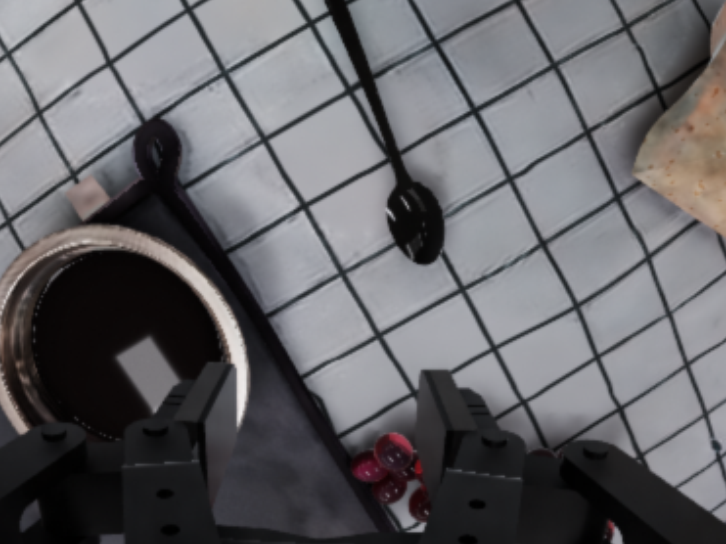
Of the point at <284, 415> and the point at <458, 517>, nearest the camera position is the point at <458, 517>.
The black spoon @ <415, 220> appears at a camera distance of 30.3 centimeters.
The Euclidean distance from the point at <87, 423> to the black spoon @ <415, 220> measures 20.0 centimeters.
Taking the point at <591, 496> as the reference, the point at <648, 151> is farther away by 18.3 centimeters.
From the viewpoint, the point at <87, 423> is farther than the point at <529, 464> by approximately 18.7 centimeters.
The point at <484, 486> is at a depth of 8.8 centimeters.
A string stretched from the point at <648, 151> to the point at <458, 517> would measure 25.5 centimeters.
